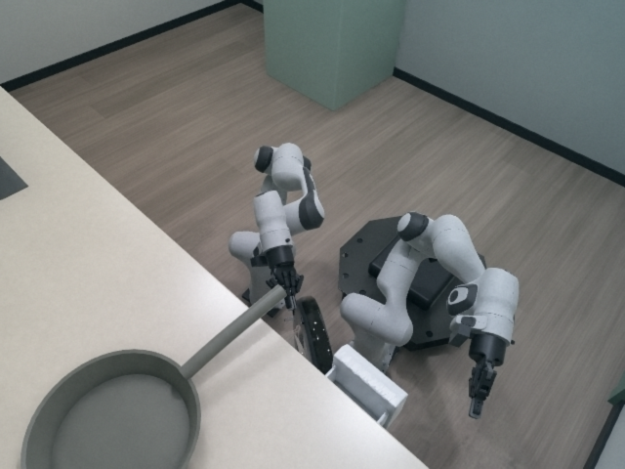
### Please report the distance between the lens and the pan at (122, 393). I need it in feet. Digits only.
2.5

### Tell which is farther away: the spot at pixel (243, 172) or the spot at pixel (152, 421).
spot at pixel (243, 172)

### How far back from the lens is the spot at pixel (363, 173)? I need it in feet. Digits only.
8.3

